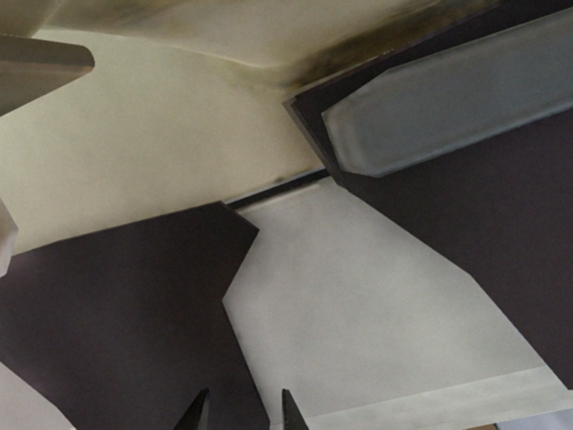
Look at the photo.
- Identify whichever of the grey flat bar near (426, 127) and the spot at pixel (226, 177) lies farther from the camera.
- the spot at pixel (226, 177)
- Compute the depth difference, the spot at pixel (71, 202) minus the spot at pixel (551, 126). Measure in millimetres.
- 43 mm
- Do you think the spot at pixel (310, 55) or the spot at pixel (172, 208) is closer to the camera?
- the spot at pixel (310, 55)
